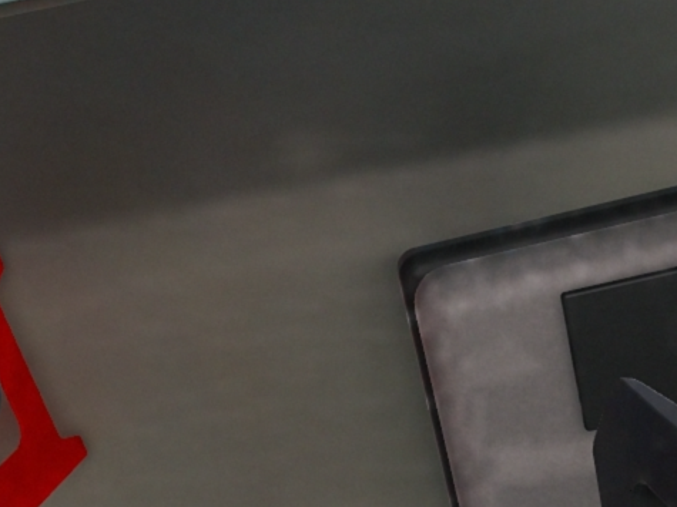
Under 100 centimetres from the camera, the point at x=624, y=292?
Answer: yes
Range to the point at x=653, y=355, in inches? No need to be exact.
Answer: 32 inches
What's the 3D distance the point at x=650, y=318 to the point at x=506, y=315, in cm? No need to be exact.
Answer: 14 centimetres
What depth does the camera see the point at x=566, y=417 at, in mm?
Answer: 832 millimetres
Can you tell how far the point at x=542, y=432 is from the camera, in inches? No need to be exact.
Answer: 33 inches
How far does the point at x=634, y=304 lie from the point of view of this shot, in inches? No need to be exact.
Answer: 31 inches
